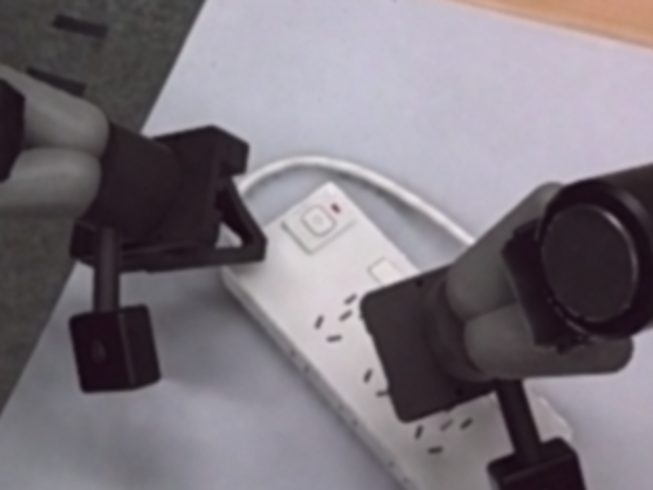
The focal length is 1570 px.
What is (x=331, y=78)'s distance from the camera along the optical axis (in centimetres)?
101.5

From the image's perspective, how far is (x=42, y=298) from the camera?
5.406 ft

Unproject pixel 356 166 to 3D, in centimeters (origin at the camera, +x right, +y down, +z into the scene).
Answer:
(1.9, -4.8, 97.0)

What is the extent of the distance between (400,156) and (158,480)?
25.3cm

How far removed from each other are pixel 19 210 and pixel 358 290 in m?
0.21

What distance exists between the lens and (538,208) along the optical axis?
68.3 centimetres

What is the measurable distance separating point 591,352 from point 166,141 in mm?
286

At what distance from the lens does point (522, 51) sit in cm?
101.8

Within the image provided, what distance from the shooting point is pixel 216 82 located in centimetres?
101.7

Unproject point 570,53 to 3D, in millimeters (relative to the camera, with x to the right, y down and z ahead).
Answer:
(158, -124, 1015)

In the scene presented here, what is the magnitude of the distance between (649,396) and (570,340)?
252mm

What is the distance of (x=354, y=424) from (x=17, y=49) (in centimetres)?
103.9

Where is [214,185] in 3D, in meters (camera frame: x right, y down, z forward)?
(-0.058, -0.031, 0.823)

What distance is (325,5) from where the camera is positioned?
104.3 cm

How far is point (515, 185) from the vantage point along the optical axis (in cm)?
97.0

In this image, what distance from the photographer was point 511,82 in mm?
1007

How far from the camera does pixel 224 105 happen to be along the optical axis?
3.308ft
